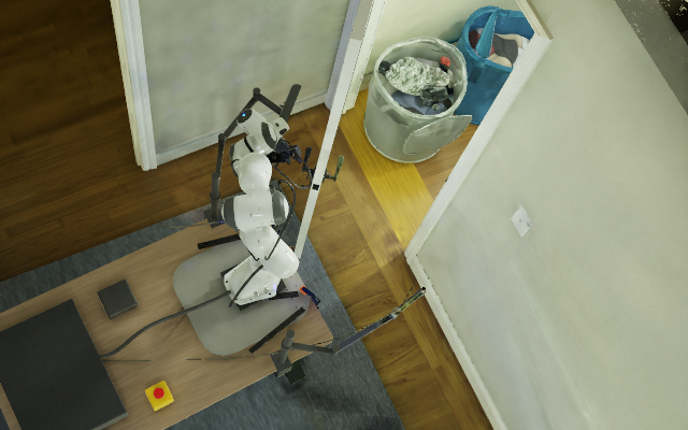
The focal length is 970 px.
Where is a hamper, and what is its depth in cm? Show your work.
Position in the image: (399, 124)
Endpoints: (408, 39), (422, 161)
Apparent size = sqrt((422 - 408)**2 + (161 - 39)**2) = 123 px
Actual size ~ 63.6 cm
Distance from the camera = focal length * actual size / apparent size = 970 * 63.6 / 123 = 501.6 cm
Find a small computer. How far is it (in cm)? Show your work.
Position in the image: (117, 305)
Endpoints: (103, 306), (131, 292)
Apparent size = sqrt((131 - 103)**2 + (306 - 292)**2) = 31 px
Actual size ~ 11.7 cm
Distance from the camera = focal length * actual size / apparent size = 970 * 11.7 / 31 = 366.1 cm
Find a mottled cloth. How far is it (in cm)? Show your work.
Position in the image: (406, 81)
Endpoints: (410, 94), (422, 63)
Apparent size = sqrt((422 - 410)**2 + (94 - 63)**2) = 33 px
Actual size ~ 15.8 cm
Distance from the camera = focal length * actual size / apparent size = 970 * 15.8 / 33 = 464.4 cm
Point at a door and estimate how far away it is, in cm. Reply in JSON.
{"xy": [321, 169], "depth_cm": 368.5}
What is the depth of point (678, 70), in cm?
243.6
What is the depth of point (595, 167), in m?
2.88
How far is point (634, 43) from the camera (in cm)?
247.7
